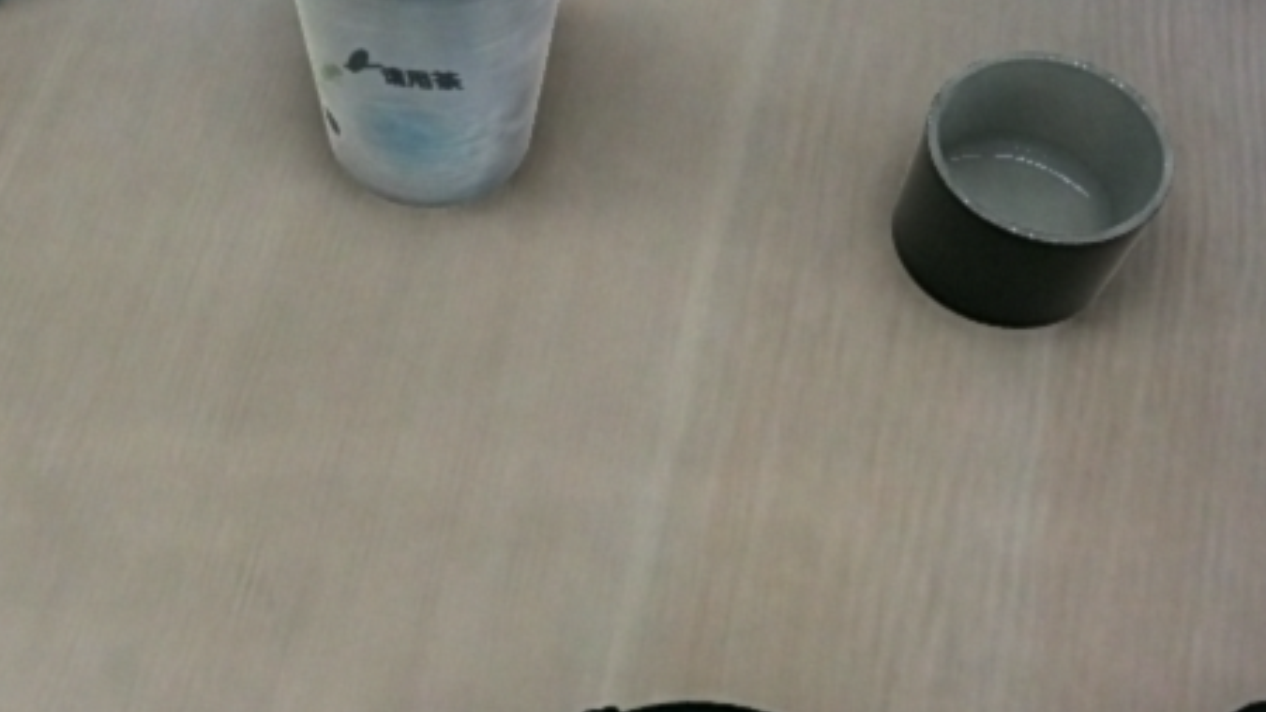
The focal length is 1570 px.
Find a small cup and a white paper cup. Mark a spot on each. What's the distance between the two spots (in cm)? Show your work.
Small cup: pixel (1045, 144), depth ~ 40.0 cm
White paper cup: pixel (423, 74), depth ~ 35.3 cm
Offset in the image plane ~ 15.8 cm
Depth offset = 40.0 - 35.3 = 4.7 cm
Straight-line distance = sqrt(offset in the image plane**2 + depth offset**2) = sqrt(15.8**2 + 4.7**2) = 16.5 cm
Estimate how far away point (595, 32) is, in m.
0.434
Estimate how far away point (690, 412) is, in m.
0.376
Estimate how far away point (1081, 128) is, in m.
0.390
